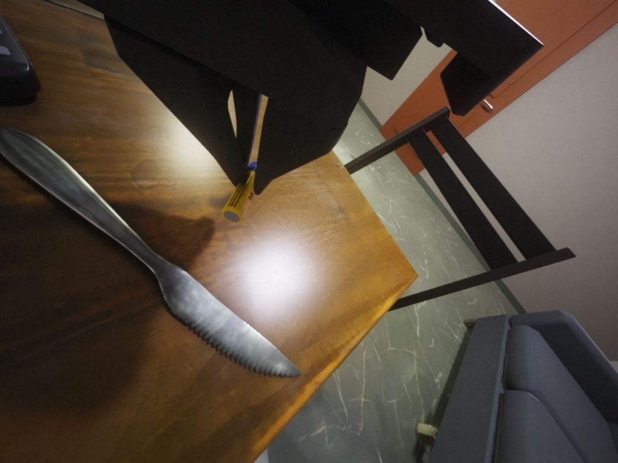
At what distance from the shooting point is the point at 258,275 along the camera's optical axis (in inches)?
5.64

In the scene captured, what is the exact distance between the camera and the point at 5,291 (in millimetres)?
83

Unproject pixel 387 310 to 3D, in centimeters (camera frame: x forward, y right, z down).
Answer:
(19.4, 7.7, 7.7)

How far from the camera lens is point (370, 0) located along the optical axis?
0.200ft

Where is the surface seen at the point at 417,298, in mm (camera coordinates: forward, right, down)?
(455, 251, 155)

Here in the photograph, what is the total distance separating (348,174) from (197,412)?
277 mm

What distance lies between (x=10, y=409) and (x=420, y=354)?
1.583m

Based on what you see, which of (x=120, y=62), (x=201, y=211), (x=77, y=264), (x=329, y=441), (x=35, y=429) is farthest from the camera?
(x=329, y=441)

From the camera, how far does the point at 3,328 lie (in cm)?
7.9

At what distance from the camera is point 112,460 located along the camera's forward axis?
0.253ft

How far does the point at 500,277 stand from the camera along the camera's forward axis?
40.1 centimetres

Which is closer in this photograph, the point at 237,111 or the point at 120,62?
the point at 237,111

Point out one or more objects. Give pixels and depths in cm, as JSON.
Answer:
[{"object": "yellow battery", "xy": [236, 207], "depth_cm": 9.8}, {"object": "silver knife", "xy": [210, 314], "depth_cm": 11.4}]

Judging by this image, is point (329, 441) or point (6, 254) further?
point (329, 441)

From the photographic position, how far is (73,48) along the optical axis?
0.154 metres

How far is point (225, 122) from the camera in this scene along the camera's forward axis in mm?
67

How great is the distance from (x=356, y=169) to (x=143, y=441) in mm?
684
